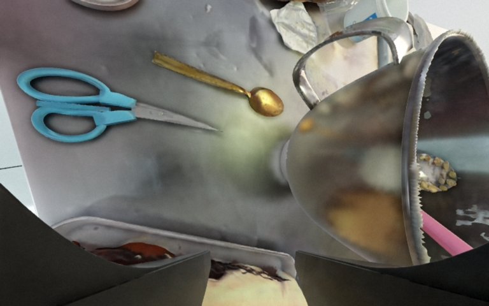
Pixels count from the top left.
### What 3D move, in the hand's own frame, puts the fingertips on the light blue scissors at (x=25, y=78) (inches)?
Left by 8.2 inches / up by 4.6 inches / forward by 3.3 inches

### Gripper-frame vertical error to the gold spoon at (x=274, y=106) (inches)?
Up by 3.6 inches

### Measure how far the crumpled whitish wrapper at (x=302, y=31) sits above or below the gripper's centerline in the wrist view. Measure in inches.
Up by 9.0 inches

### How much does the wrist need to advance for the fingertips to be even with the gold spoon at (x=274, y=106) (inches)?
8.2 inches

